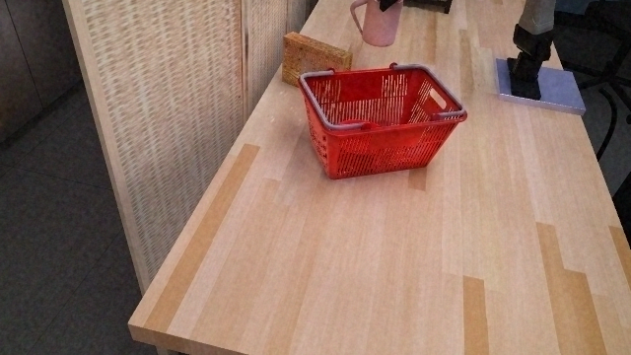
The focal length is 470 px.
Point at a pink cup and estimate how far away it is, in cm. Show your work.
Location: (380, 21)
Endpoints: (356, 23), (398, 23)
Size in the image = 398 − 356 = 42 px
Actual size ≈ 9.2 cm
Depth = focal length × actual size / size in the image = 470 × 9.2 / 42 = 103.0 cm
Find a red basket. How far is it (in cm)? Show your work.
Location: (321, 144)
Endpoints: (308, 127), (464, 104)
Size in the image = √((464 − 308)² + (127 − 104)²) = 158 px
Actual size ≈ 29.5 cm
Depth = focal length × actual size / size in the image = 470 × 29.5 / 158 = 87.8 cm
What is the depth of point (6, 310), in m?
1.499
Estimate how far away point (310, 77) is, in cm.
92.8
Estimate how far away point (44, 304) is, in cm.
152.5
